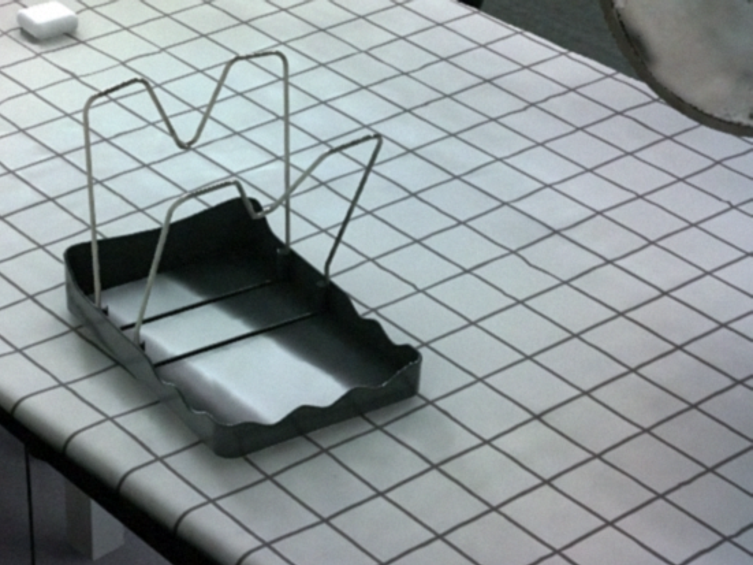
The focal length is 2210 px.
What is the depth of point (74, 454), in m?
1.230
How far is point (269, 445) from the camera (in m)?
1.227
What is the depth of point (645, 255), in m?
1.411
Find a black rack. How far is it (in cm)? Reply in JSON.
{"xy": [239, 303], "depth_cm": 135.5}
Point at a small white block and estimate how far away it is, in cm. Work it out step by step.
Pixel: (45, 15)
Edge pixels: (20, 27), (73, 13)
Apparent size = √((73 − 20)² + (27 − 13)²) = 55 px
True size ≈ 4.2 cm
Depth = focal length × true size / apparent size = 2210 × 4.2 / 55 = 168.8 cm
